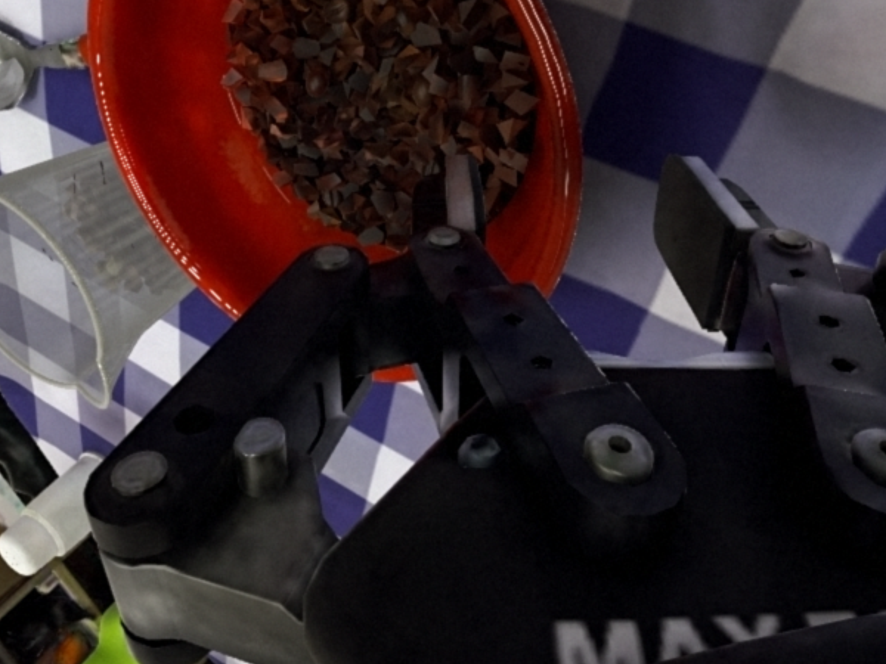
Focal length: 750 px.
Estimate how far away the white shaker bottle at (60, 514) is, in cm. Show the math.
True size ~ 3.9 cm
Edges: (40, 492), (82, 538)
Apparent size = sqrt((82 - 40)**2 + (538 - 492)**2) = 62 px
Distance = focal length * true size / apparent size = 750 * 3.9 / 62 = 47.2 cm
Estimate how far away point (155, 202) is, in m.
0.258
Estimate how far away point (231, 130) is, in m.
0.274
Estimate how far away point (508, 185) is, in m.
0.230
